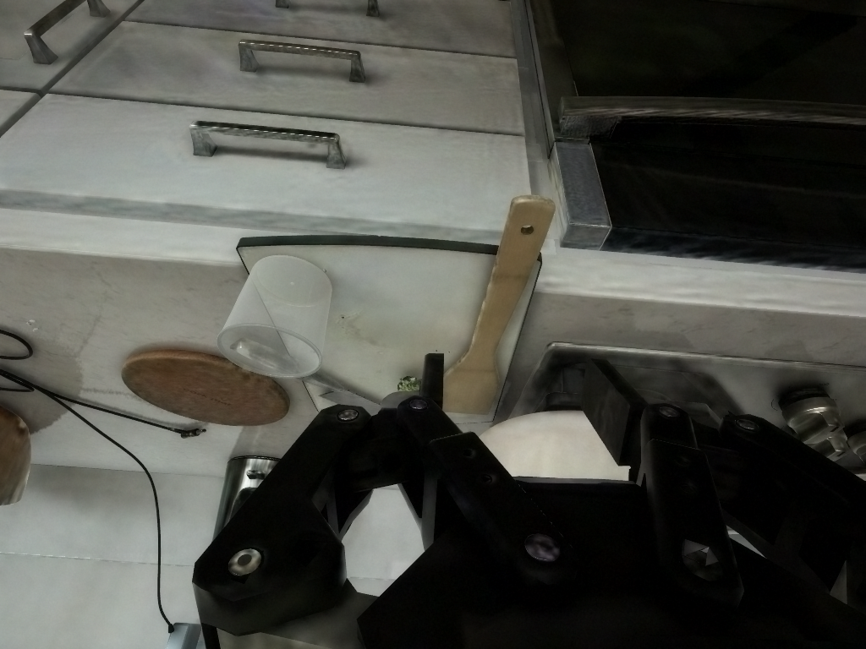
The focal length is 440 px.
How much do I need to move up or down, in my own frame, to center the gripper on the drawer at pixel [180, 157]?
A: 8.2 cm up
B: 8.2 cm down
A
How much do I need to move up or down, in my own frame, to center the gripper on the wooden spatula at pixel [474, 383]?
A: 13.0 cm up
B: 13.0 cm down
B
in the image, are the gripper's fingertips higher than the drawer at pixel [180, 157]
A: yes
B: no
B
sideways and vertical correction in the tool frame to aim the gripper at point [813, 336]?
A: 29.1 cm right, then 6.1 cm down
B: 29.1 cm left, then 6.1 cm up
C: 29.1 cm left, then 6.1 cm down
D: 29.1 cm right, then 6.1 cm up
A
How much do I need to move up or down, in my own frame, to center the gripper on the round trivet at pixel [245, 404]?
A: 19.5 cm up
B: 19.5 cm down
B
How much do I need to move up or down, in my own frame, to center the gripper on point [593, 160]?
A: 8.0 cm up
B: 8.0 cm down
A
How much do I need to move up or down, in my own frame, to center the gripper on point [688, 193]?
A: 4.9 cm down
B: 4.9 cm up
B
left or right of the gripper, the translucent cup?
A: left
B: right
A
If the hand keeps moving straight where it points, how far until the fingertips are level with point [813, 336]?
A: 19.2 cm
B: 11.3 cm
A
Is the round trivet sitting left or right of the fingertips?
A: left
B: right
A
